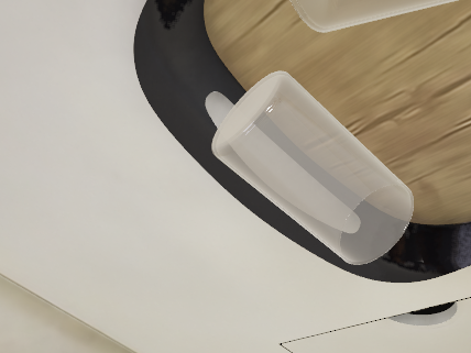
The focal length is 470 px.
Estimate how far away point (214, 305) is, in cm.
53.8
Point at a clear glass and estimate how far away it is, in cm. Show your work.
Position in the image: (341, 191)
Endpoints: (237, 101), (392, 247)
Size in the image = √((392 − 237)² + (247 − 101)²) = 213 px
Physical size ≈ 13.0 cm
Depth = focal length × physical size ÷ size in the image = 470 × 13.0 ÷ 213 = 28.7 cm
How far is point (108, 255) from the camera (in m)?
0.517
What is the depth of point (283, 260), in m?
0.446
